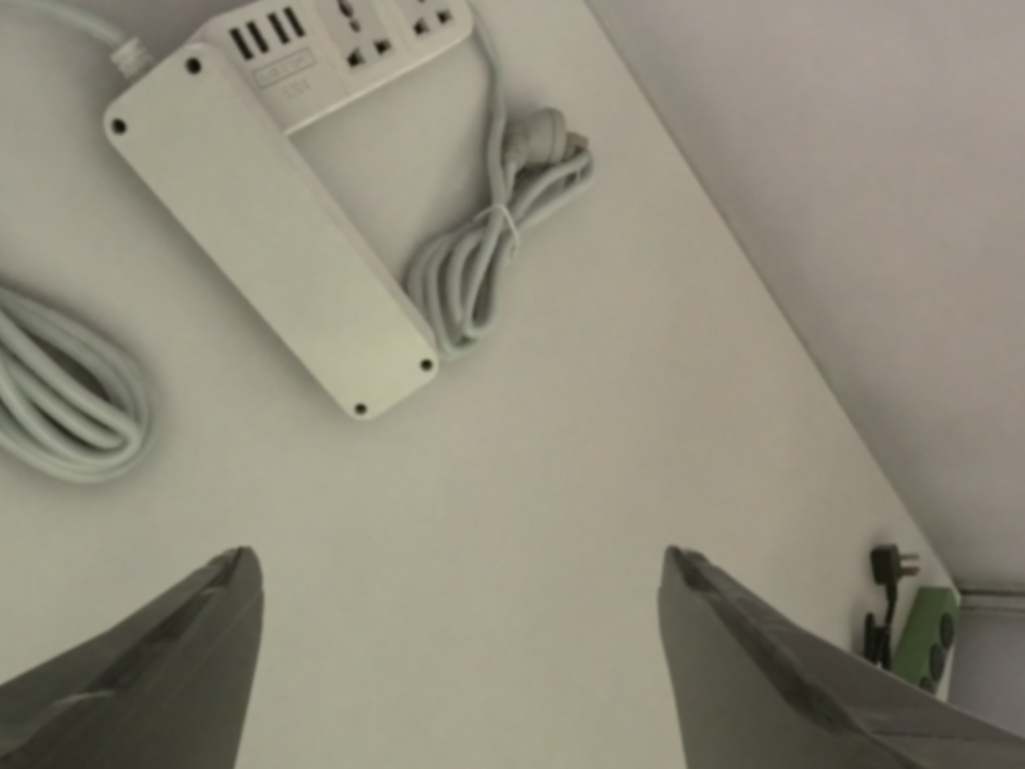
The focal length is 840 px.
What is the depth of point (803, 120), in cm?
60.5
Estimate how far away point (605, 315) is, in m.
0.545
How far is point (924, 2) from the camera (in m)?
0.508
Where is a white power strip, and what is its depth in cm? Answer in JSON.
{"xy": [236, 153], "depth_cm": 31.5}
